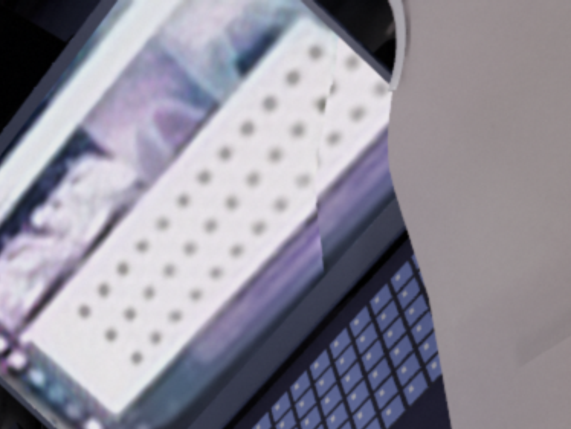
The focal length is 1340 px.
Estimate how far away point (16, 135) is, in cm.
82.5
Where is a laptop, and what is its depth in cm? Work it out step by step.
Position in the image: (187, 170)
Edges: (38, 82), (311, 332)
Span in pixels = √((311 − 38)² + (332 − 82)²) = 370 px
Actual span ≈ 22.4 cm
Distance from the camera = focal length × actual span / span in pixels = 1340 × 22.4 / 370 = 81.1 cm
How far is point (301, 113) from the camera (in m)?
0.785
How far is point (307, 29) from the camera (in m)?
0.772
